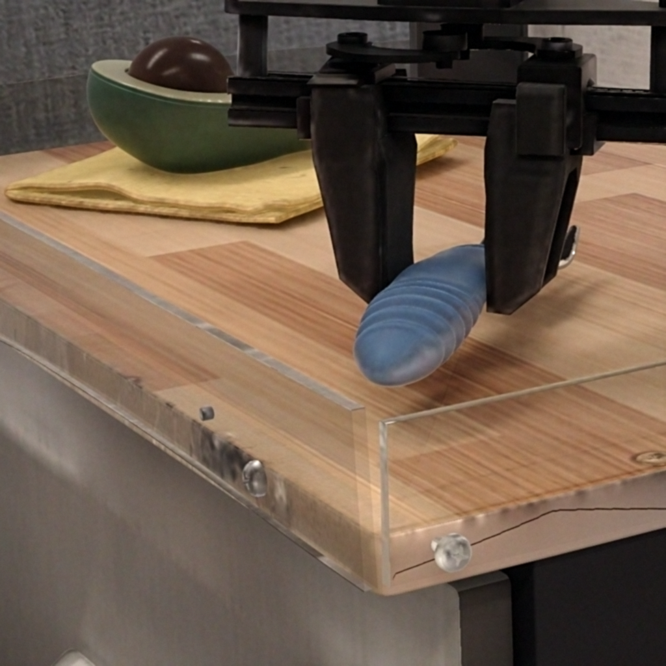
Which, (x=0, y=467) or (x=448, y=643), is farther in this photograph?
(x=0, y=467)

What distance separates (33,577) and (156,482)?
0.124 m

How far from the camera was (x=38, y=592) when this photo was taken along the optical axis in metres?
0.638

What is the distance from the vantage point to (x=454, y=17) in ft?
1.438

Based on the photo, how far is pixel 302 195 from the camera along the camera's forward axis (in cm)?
62.2

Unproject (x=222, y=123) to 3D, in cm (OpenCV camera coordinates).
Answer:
(-3.4, -6.4, 64.6)

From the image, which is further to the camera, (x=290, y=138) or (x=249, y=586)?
(x=290, y=138)

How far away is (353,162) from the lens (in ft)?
1.480

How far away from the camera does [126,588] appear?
1.855 ft

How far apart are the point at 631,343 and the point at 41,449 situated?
0.661ft

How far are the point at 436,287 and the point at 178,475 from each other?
105 millimetres

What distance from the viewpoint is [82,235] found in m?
0.619

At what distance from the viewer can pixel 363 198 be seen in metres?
0.453

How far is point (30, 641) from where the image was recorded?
654 millimetres

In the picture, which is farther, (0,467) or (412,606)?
(0,467)

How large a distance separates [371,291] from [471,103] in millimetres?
46

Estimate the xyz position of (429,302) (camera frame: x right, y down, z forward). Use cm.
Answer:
(2.0, -0.6, 43.6)
